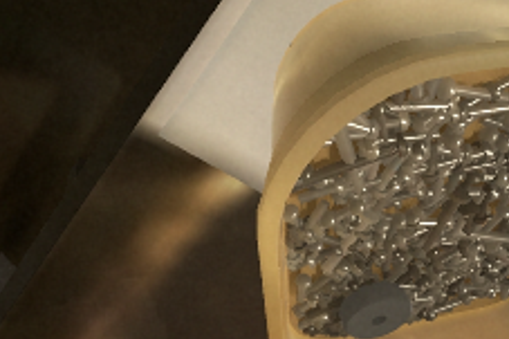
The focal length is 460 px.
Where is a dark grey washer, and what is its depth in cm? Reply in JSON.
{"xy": [384, 306], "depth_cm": 18.9}
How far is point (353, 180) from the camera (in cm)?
15.2
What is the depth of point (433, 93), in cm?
13.7
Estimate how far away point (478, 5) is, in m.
0.098
